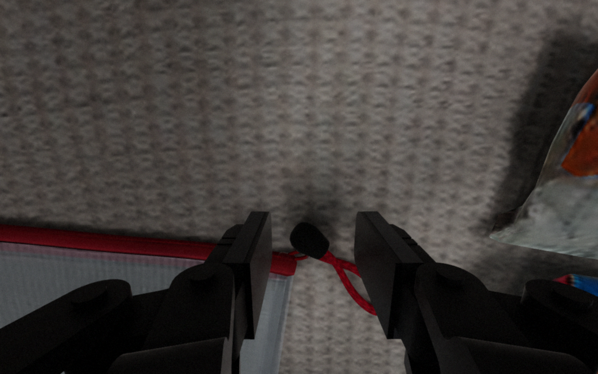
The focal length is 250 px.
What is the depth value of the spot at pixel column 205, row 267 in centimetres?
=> 5
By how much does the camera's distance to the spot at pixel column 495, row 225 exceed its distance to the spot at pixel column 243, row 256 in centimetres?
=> 5
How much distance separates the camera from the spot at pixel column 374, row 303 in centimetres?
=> 7
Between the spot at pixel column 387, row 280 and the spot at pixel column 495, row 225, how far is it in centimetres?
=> 8
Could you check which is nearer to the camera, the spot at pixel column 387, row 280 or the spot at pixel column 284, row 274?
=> spot at pixel column 387, row 280
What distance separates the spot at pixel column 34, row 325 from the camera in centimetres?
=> 4
